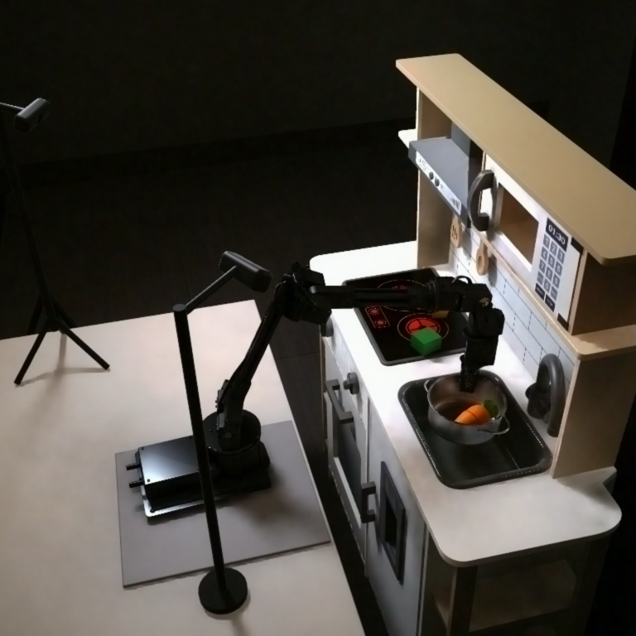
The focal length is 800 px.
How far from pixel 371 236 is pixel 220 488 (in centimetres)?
169.7

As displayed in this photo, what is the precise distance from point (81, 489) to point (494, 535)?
676mm

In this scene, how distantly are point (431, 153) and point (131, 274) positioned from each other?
1562mm

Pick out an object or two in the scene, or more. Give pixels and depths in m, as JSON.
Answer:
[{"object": "microwave door", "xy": [532, 255], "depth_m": 1.071}, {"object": "tap spout", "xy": [546, 367], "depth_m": 1.187}, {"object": "green block", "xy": [427, 339], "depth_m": 1.376}]

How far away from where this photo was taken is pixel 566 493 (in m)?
1.126

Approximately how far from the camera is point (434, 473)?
1165 millimetres

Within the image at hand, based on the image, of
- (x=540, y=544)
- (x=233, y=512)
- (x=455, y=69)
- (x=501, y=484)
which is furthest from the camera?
(x=455, y=69)

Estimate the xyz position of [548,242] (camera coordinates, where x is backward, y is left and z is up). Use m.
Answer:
(-1.002, -0.288, 0.095)

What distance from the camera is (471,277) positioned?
5.002ft

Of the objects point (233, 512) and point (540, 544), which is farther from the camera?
point (233, 512)

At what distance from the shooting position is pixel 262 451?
4.444ft

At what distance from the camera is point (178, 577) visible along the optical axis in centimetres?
117.6

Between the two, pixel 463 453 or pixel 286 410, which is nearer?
pixel 463 453

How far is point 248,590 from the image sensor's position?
3.790ft

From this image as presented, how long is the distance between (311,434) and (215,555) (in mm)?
951

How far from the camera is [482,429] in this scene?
119.5 centimetres

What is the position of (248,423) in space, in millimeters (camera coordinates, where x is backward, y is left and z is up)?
(-1307, 114, -172)

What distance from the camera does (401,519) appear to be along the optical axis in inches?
49.21
